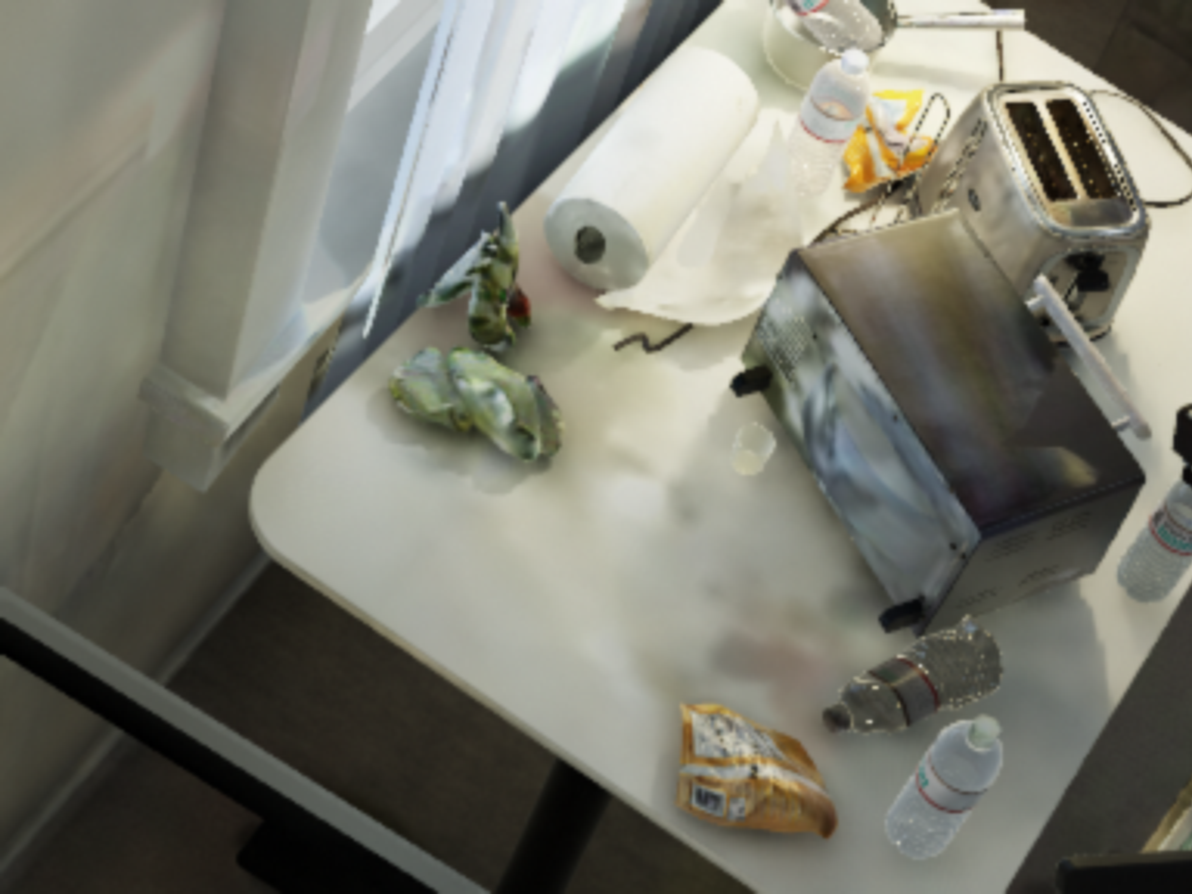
Compute the depth of the orange snack bag at (721,780) in camera coordinates.
Answer: 2.45 meters
What's the actual width across the toaster oven at (914,445)?
Answer: 0.31 meters
Looking at the empty clear bottle at (926,662), how wide is it?
Answer: 0.07 meters
